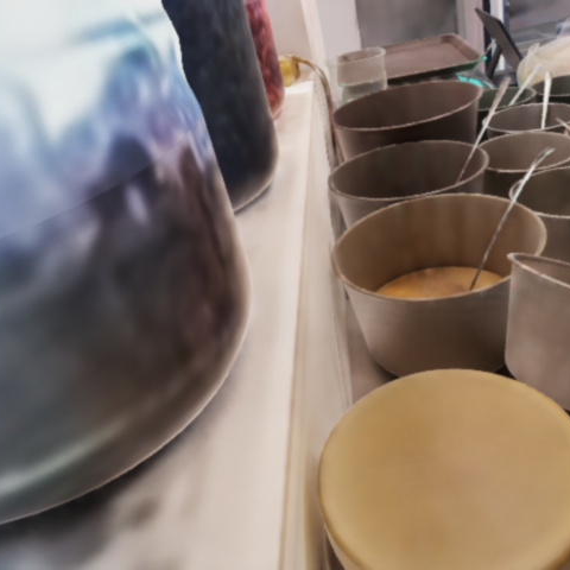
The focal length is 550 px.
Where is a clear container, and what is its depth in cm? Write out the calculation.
Location: (350, 77)
Edge pixels: (330, 82), (384, 68)
Size in pixels = √((384 − 330)² + (82 − 68)²) = 56 px
Physical size ≈ 9.6 cm
Depth = focal length × physical size ÷ size in pixels = 550 × 9.6 ÷ 56 = 94.3 cm
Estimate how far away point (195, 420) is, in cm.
22.3
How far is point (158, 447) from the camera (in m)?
0.200
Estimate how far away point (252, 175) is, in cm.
38.9
